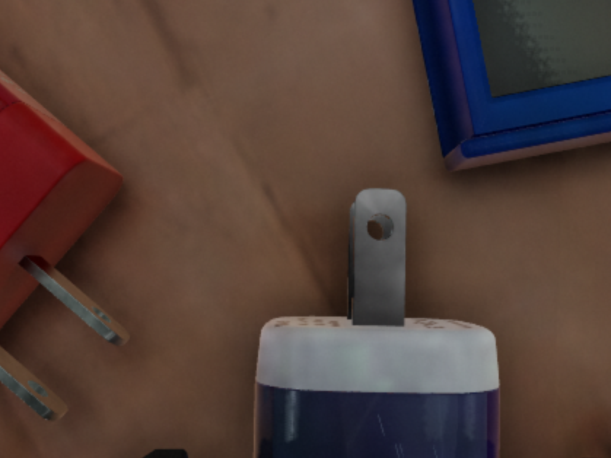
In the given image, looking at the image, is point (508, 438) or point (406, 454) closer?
point (406, 454)

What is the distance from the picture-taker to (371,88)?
12.5cm

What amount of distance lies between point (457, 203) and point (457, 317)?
17 mm

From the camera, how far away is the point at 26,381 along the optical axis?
108mm

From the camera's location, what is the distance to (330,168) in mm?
124

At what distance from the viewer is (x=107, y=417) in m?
0.12

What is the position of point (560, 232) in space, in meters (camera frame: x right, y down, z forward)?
(0.038, 0.001, 0.123)

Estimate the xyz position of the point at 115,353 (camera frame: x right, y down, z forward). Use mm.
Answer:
(-28, 18, 123)

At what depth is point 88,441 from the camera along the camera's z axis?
12.2 centimetres

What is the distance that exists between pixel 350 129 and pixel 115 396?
5.3cm

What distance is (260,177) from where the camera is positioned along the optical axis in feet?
0.41

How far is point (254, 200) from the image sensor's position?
12.4 cm

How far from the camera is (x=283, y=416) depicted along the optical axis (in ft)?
0.31

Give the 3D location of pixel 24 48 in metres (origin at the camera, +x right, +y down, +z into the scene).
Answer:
(-0.042, -0.027, 0.125)

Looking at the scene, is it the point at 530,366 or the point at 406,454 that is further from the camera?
the point at 530,366

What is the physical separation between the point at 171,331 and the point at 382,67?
0.165 ft

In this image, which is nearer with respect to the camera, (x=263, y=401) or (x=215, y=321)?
(x=263, y=401)

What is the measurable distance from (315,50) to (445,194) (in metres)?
0.03

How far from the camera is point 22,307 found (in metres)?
0.12

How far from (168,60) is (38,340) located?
0.05 m
